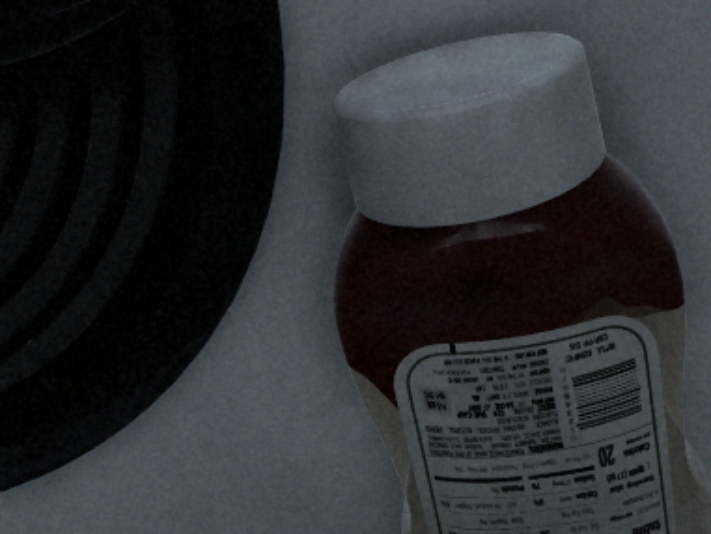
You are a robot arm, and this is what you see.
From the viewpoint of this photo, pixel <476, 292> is 0.189 m away.
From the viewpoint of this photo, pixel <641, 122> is 0.234 m away.
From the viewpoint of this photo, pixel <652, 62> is 0.227 m away.
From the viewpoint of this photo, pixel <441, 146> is 0.178 m away.
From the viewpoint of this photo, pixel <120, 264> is 0.237 m away.
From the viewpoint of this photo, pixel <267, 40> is 0.220 m away.
